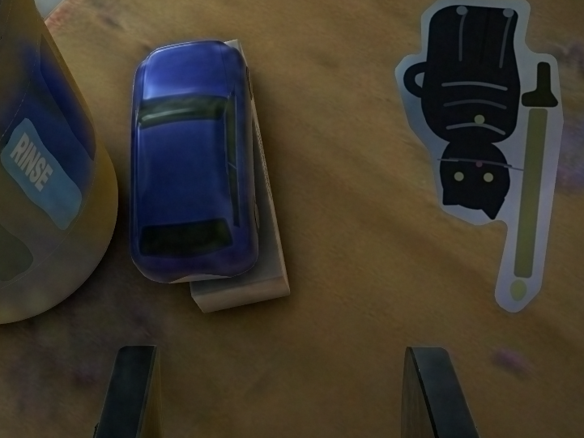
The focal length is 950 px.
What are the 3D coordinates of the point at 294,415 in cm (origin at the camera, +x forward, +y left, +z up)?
(24.4, -0.1, -5.0)

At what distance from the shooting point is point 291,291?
0.844ft

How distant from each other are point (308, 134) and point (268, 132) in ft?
0.04

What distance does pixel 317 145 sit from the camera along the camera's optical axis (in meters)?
0.27

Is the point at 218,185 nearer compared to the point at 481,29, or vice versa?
the point at 218,185

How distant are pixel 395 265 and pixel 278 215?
36 mm

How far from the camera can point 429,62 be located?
0.28 meters

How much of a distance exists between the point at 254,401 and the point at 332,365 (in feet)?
0.07

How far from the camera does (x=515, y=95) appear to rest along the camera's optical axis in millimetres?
272

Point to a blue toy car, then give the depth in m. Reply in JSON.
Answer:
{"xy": [176, 157], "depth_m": 0.236}

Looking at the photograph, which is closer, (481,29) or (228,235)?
(228,235)

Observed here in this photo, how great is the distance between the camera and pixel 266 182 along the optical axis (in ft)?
0.85

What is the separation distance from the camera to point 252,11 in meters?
0.29

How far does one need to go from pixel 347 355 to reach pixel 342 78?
84 mm

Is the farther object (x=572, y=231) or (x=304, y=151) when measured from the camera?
(x=304, y=151)

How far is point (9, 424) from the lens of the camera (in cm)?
25.3

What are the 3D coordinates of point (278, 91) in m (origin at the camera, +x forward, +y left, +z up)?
(0.283, 0.004, 0.038)

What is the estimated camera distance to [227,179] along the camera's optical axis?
234 mm
